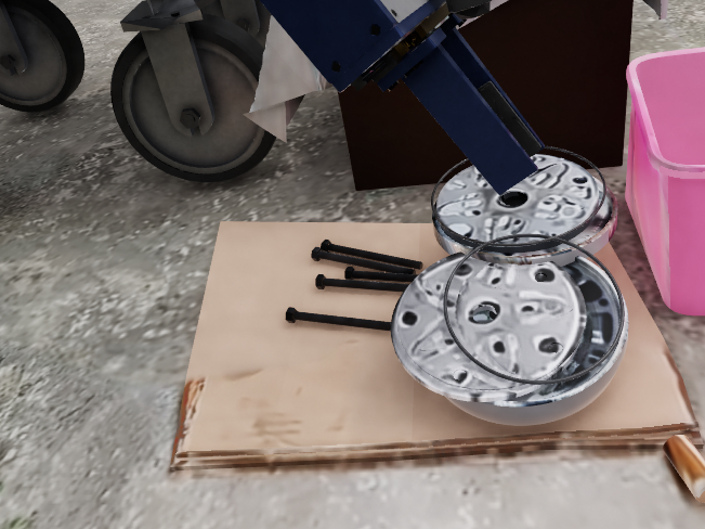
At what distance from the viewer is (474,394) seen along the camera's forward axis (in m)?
0.42

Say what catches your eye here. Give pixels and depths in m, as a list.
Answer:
- short copper-brown cylinder (691,459): 0.386 m
- long black bolt (323,319): 0.549 m

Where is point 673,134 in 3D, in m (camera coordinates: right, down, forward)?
(0.281, -0.113, 0.613)

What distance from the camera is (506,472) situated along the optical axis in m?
0.42

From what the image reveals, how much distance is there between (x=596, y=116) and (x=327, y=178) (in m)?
0.28

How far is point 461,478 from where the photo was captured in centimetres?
42.0

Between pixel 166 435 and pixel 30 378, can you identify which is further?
pixel 30 378

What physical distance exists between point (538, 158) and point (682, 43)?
0.49 metres

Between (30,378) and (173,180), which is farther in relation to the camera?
(173,180)

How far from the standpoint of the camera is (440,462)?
43.2 cm

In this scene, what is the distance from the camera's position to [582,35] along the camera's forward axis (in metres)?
0.62

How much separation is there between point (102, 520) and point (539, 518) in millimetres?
267

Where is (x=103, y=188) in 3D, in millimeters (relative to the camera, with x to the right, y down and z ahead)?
(-296, -91, 840)

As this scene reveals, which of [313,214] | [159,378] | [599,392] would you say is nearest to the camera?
[599,392]

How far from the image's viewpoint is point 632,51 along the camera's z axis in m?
0.92

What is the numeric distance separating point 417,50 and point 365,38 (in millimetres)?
40

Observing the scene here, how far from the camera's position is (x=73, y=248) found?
0.73m

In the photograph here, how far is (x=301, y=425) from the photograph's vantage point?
1.544 feet
